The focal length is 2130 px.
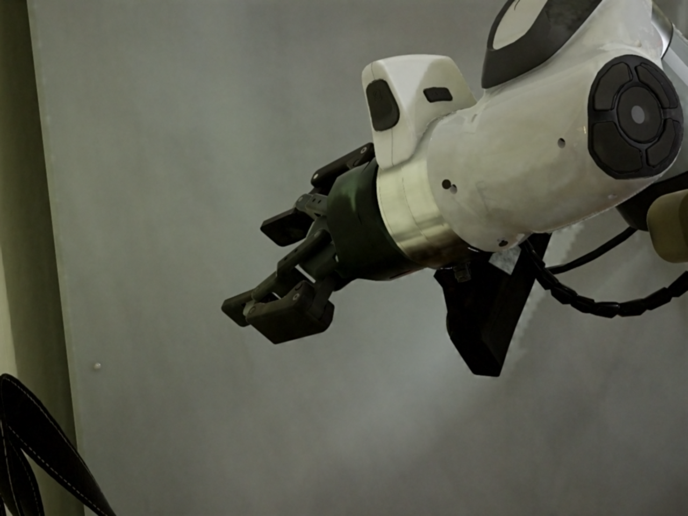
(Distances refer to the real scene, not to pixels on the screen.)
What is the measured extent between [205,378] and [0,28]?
0.43 m

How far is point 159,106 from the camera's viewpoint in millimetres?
2082

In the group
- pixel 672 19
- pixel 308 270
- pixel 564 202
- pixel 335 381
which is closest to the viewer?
pixel 564 202

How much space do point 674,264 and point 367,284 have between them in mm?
313

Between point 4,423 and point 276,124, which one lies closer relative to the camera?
point 4,423

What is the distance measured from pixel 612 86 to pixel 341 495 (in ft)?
3.86

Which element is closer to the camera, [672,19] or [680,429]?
[672,19]

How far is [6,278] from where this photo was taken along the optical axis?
86.19 inches

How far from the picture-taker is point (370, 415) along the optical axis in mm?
2235

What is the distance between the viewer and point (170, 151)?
210.3 centimetres

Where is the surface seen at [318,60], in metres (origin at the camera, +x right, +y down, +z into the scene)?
(-0.025, -0.191, 2.068)

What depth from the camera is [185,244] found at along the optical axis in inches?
84.47

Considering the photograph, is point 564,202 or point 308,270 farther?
point 308,270

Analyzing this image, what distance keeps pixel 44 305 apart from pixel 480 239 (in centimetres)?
131.0

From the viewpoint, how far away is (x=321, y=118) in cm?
209.3

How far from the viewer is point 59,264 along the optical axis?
215.2 cm

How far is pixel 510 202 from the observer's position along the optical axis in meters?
1.20

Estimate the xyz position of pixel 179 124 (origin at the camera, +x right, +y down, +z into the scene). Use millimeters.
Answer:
(-161, -131, 2091)

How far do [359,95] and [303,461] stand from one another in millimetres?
416

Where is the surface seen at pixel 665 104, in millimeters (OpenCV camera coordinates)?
(177, -85, 1178)

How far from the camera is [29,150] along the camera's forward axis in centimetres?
242.6

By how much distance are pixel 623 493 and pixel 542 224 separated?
3.700 ft

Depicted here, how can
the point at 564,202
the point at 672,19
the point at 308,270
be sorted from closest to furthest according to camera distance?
1. the point at 564,202
2. the point at 308,270
3. the point at 672,19
